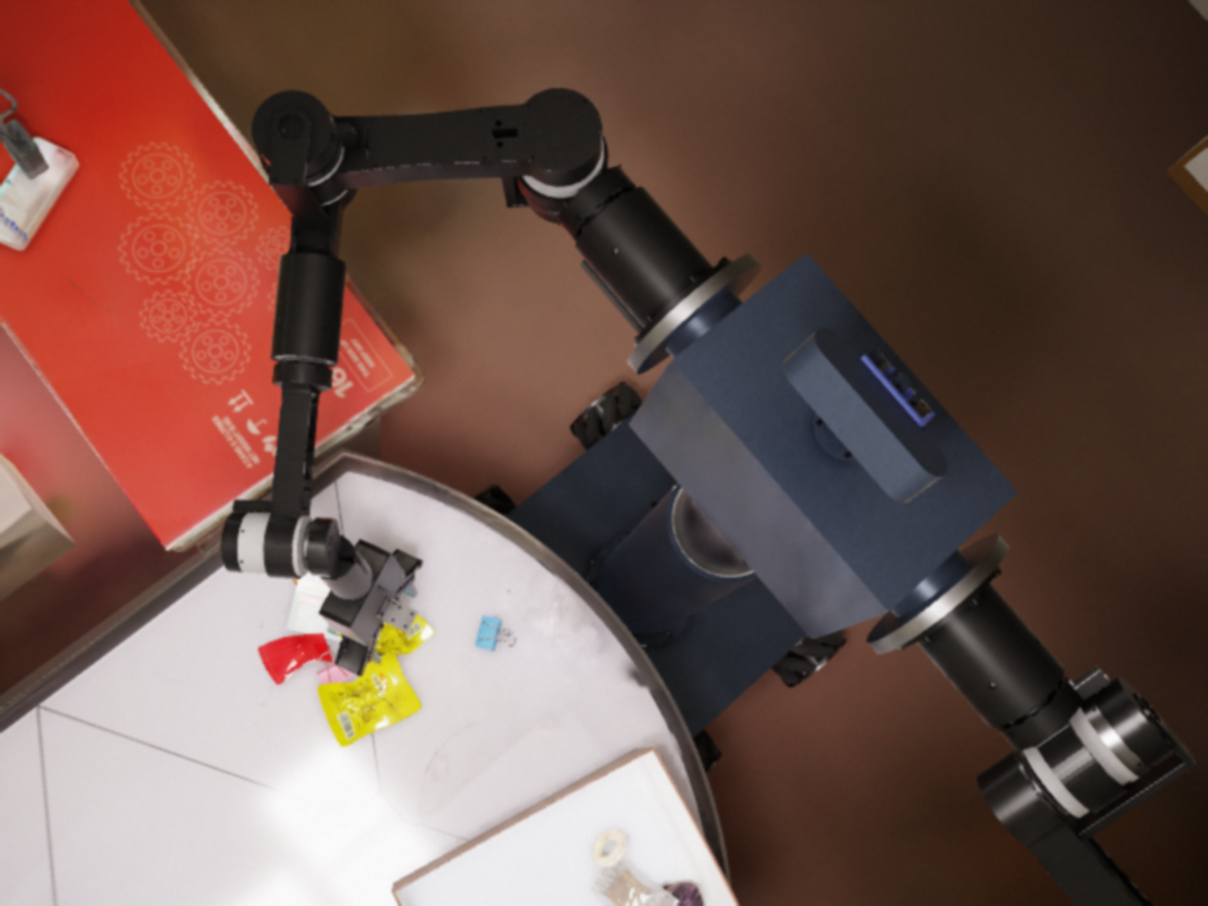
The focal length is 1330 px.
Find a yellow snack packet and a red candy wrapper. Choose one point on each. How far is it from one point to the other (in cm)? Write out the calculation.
Yellow snack packet: pixel (383, 688), depth ≈ 163.4 cm
Red candy wrapper: pixel (305, 648), depth ≈ 163.1 cm
Gap across the image ≈ 10.6 cm
Depth gap = 163.4 - 163.1 = 0.3 cm
Distance = √(gap across the image² + depth gap²) = √(10.6² + 0.3²) = 10.6 cm
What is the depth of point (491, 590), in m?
1.699
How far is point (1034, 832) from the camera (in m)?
1.286
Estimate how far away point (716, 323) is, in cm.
130.3
